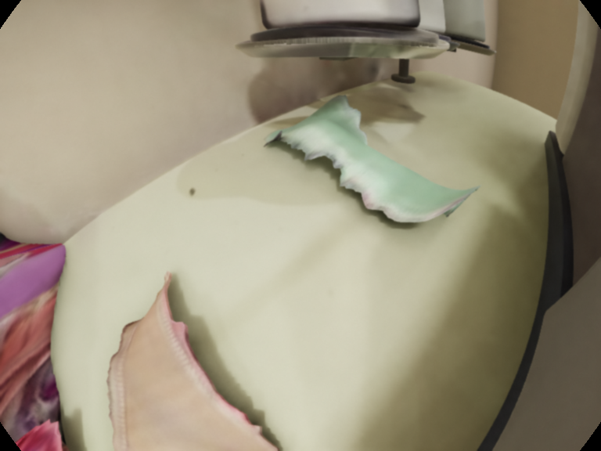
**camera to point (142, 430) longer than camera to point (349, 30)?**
Nope

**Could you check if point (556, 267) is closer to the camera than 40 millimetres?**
Nope

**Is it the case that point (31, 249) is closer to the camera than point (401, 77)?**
Yep

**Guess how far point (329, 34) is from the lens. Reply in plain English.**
Somewhere near 89 millimetres.

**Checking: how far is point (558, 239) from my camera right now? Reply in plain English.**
Somewhere near 80 millimetres.

